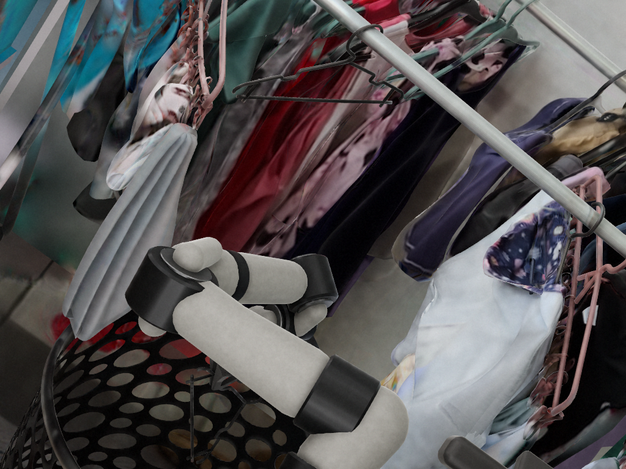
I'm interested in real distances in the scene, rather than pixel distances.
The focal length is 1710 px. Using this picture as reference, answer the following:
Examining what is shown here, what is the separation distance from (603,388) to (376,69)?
616 mm

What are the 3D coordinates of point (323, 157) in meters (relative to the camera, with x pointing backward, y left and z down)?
(-2.555, -0.016, -0.115)

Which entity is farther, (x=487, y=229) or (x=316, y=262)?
(x=487, y=229)

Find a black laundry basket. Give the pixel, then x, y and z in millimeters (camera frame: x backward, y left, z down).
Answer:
[61, 455], at (-2211, 326, 287)

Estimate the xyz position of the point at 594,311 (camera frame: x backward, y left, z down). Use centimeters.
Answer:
(-214.7, -35.4, 9.7)

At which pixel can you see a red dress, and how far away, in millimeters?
[236,203], 2600 millimeters

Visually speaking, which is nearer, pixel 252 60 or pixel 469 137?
pixel 252 60

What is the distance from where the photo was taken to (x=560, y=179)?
7.864ft

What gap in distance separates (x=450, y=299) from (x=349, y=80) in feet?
1.16

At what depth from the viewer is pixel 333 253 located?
9.003 feet

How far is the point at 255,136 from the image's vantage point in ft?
8.32

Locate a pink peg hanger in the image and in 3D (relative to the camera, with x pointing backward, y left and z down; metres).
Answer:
(197, 33), at (-2.222, 0.150, -0.261)

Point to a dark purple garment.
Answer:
[428, 240]

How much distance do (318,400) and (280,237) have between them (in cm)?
86.9

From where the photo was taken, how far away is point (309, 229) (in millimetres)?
2617

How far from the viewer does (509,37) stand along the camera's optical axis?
8.189 ft

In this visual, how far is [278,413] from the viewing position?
250.2 cm

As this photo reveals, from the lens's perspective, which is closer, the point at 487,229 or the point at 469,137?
the point at 487,229

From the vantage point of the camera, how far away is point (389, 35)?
2.40m

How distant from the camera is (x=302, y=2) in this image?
8.037 ft

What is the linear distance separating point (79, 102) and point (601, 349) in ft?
3.02
